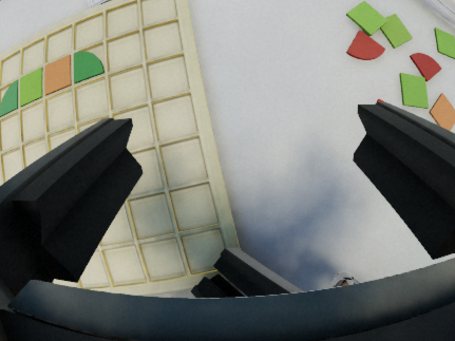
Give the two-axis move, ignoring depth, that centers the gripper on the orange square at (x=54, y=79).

Left 5.7 in; up 0.8 in.

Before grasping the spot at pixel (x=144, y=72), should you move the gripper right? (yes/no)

No.

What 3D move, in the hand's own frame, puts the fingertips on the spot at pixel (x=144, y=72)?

Left 2.6 in; up 0.7 in; forward 3.1 in.

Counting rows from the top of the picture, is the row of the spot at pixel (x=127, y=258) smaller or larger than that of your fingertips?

Larger.

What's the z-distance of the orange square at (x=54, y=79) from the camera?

6.4 in.

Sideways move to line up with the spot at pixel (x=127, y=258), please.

Left 3.2 in.

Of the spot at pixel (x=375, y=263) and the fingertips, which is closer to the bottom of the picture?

The spot at pixel (x=375, y=263).

